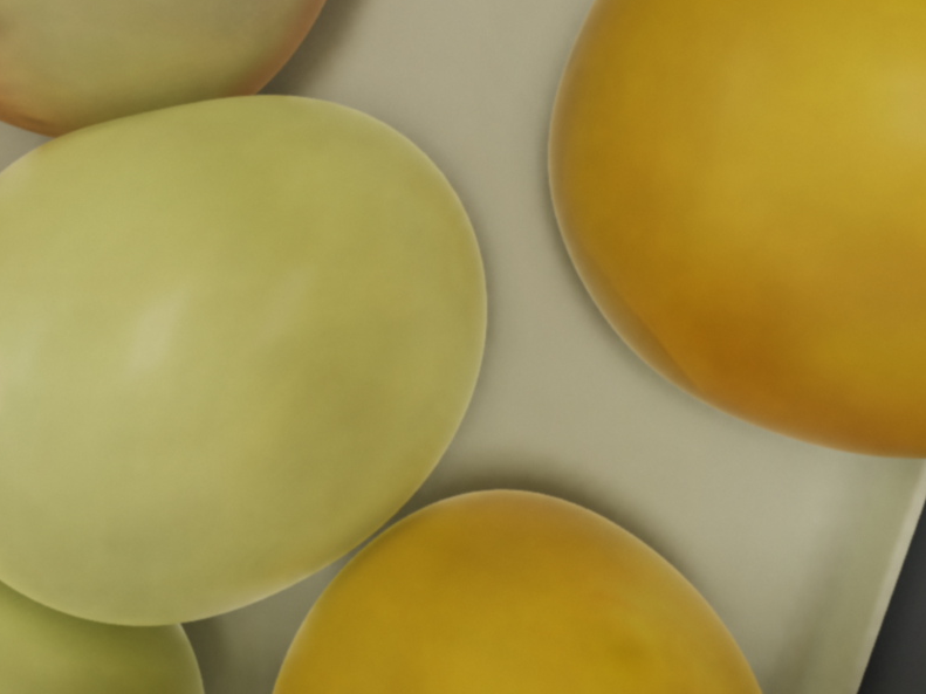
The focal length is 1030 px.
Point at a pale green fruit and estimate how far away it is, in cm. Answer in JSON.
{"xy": [73, 396], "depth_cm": 11.5}
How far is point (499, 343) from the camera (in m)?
0.187
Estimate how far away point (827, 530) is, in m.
0.196
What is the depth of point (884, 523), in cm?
18.7
